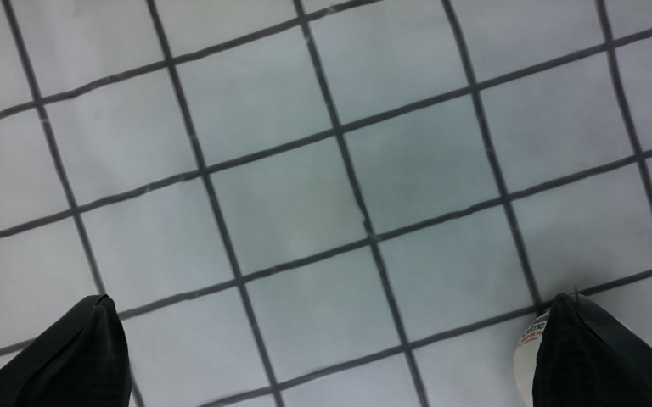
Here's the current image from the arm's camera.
Query: The point at x=182, y=41 and the point at x=545, y=320: distance (m)?
Result: About 0.152 m.
Query: Work out how far the point at x=28, y=380 is from the camera's viewpoint. Answer in m.
Result: About 0.077 m.
Query: Is the point at x=545, y=320 in excess of 0.3 m from the lens? Write 1 for yes and 0 for no.
Result: 0
Query: What depth would a depth sensor at the camera report for the point at x=614, y=171 (m)?
Result: About 0.220 m.
Query: Please tell me the depth of the point at x=394, y=11 as seen from the camera. Answer in m.
Result: About 0.217 m.
Query: How far from the camera would you say the point at x=182, y=41 is (m)?
Result: About 0.220 m.
Query: Looking at this photo, what's the depth of the point at x=171, y=212 (m)?
Result: About 0.218 m.
